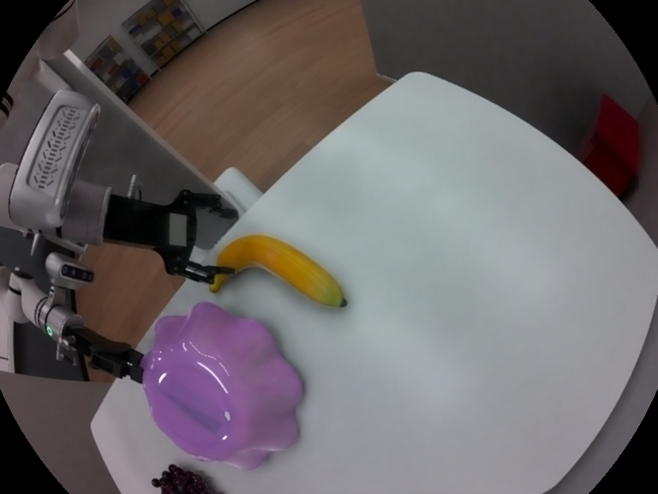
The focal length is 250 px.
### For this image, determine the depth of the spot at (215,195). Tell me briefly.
Maybe 25.9cm.

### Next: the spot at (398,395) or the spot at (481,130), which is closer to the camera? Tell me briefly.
The spot at (398,395) is the nearer one.

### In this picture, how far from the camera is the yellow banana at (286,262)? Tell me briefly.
That's 26.6cm.

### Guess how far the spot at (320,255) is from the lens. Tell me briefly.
Somewhere near 29.9cm.

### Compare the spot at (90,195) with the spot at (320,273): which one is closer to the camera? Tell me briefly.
The spot at (90,195) is closer to the camera.

